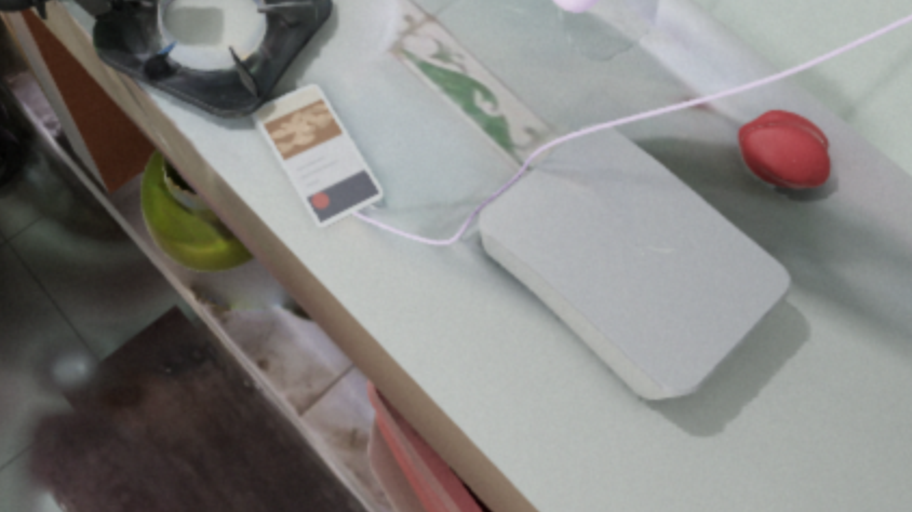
Depth estimate for the pan support at (286, 24), please.
[A] 635 mm [B] 1087 mm
=> B
Can you tell whether the grey box at (601, 243) is broader than 400 mm?
[A] No [B] Yes
=> A
How wide is the mobile phone at (294, 119) from the gripper's point of view?
[A] 168 mm [B] 86 mm
=> B
What's the span of the grey box at (601, 243) along its longest direction?
[A] 149 mm [B] 86 mm [C] 258 mm [D] 446 mm
=> C
